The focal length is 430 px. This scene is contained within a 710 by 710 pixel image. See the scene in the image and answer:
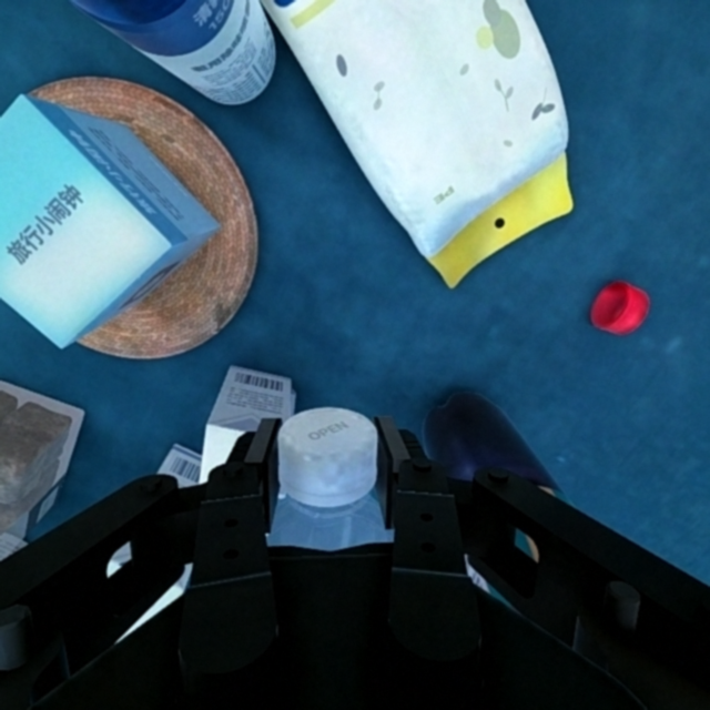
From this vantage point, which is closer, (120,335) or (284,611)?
(284,611)

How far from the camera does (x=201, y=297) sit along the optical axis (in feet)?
0.87

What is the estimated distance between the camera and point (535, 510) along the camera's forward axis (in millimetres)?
95

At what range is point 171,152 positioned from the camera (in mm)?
236

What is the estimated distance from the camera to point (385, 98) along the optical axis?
0.653 feet

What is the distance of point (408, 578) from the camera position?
6.4 cm

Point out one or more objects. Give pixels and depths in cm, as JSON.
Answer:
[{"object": "light blue box", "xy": [92, 194], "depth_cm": 16.6}]

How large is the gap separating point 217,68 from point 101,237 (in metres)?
0.08

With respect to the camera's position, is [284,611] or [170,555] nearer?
[284,611]

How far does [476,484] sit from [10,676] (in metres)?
0.09

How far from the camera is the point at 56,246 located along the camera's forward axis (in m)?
0.17

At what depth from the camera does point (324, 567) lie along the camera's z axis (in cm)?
7.8

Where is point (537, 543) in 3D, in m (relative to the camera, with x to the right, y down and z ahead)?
(0.038, 0.040, 0.091)

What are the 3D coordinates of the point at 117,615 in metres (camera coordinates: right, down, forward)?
(-0.049, 0.054, 0.090)

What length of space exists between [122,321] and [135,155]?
0.10m

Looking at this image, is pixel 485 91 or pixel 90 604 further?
pixel 485 91

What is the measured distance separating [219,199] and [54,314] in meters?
0.11

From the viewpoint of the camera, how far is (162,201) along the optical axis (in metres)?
0.20
